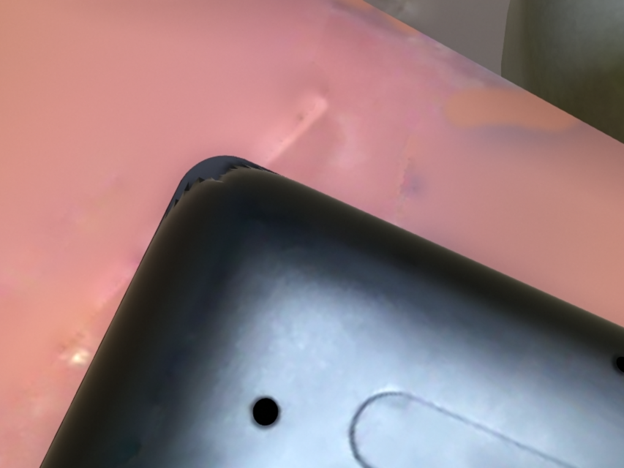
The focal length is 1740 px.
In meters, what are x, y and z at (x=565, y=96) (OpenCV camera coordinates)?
(0.125, -0.068, 0.853)

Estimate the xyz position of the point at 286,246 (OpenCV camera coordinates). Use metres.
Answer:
(-0.008, 0.004, 0.523)

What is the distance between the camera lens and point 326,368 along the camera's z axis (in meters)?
0.511

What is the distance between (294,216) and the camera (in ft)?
1.747

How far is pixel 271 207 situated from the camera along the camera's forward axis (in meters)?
0.533

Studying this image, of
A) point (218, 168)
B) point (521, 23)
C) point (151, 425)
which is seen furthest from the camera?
point (521, 23)

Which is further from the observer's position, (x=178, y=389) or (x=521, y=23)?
(x=521, y=23)

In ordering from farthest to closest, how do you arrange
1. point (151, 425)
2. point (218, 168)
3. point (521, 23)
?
point (521, 23) > point (218, 168) > point (151, 425)

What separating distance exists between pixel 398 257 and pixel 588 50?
337mm

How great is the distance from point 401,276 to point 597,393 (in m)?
0.068

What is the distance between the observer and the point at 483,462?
0.507 m

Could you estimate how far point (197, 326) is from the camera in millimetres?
514

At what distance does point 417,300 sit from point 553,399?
5.0 centimetres

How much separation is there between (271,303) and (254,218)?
29 mm

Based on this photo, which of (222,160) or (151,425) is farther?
(222,160)

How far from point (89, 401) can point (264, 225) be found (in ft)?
0.244

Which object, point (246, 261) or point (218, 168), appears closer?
point (246, 261)

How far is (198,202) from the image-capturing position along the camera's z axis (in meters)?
0.541

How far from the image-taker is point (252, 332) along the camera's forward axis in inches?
20.19

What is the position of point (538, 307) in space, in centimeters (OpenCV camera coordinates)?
(7.0, 2.3, 53.6)

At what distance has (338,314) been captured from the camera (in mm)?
516

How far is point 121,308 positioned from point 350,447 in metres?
0.087

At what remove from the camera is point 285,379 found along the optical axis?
510 millimetres
